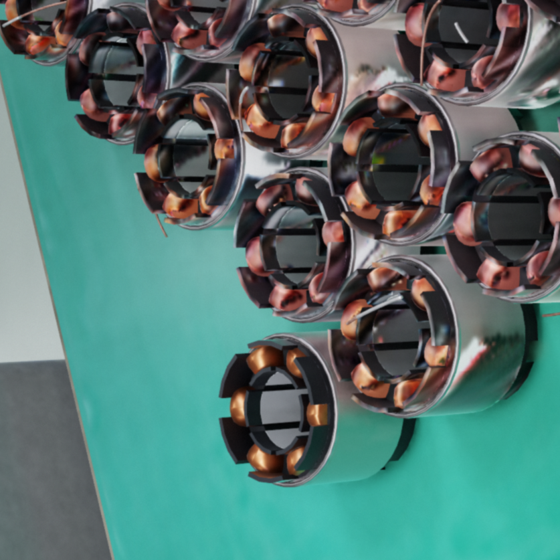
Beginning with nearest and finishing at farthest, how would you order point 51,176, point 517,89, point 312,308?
point 517,89, point 312,308, point 51,176

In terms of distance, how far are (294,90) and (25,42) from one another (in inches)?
4.49

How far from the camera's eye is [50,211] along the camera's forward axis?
778 millimetres

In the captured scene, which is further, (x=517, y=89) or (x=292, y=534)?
(x=292, y=534)

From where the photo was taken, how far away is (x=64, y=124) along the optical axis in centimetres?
77.1

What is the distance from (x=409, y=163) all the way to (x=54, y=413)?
0.765ft

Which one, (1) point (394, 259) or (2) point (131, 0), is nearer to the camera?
(1) point (394, 259)

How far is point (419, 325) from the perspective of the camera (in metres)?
0.628

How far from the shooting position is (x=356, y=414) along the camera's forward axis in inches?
24.77

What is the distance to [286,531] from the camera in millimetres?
692

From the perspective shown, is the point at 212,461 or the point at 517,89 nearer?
the point at 517,89

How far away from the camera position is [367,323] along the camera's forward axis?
2.013 ft

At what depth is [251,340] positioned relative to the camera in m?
0.702

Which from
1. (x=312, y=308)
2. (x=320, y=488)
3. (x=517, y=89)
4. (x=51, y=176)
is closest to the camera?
(x=517, y=89)

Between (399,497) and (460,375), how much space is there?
74 mm

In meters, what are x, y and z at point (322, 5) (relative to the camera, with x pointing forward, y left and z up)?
(0.621, -0.012, 0.076)

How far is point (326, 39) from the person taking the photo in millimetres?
623

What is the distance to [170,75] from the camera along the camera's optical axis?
0.676 metres

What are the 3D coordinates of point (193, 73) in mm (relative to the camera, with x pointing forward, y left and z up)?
(683, 26, 63)

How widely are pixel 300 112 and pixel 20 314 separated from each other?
1.461 metres

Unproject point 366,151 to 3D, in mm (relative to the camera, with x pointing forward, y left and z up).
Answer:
(612, -24, 35)

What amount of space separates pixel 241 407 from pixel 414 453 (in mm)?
52

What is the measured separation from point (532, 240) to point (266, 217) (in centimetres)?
8.4
